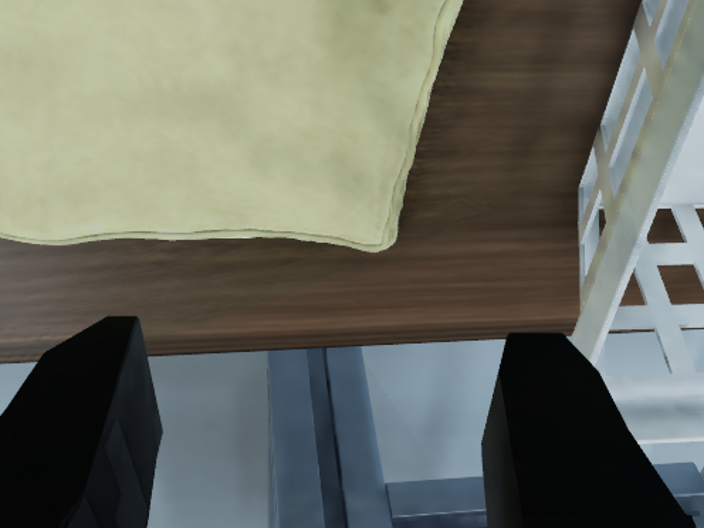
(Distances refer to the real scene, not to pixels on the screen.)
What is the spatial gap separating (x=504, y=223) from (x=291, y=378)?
0.476ft

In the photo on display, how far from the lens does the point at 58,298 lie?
227 millimetres

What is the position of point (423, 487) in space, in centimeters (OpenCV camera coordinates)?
(2.6, 8.2, 31.0)

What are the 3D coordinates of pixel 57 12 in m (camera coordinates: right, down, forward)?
(-0.057, -0.049, 0.164)

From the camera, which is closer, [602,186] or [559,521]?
[559,521]

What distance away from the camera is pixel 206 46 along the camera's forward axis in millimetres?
174

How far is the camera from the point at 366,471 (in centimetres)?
31.3

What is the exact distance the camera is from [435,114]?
0.659 ft

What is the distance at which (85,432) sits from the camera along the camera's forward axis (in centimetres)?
9.5

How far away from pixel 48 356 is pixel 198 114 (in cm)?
8.9

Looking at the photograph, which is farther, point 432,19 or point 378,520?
point 378,520

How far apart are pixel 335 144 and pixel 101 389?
0.105 metres

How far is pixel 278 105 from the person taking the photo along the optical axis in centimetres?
18.3

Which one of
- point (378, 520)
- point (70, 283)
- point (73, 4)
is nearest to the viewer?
point (73, 4)

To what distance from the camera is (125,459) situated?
105 millimetres

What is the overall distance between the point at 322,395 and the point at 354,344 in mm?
105

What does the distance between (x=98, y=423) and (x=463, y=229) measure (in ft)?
0.479

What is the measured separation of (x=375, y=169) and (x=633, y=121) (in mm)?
65

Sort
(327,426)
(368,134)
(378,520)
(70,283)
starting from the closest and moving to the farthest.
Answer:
1. (368,134)
2. (70,283)
3. (378,520)
4. (327,426)

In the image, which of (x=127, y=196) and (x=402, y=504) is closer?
(x=127, y=196)

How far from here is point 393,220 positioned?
209 mm

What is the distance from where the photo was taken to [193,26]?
170 millimetres

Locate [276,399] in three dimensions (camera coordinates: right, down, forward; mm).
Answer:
(-30, 54, 336)
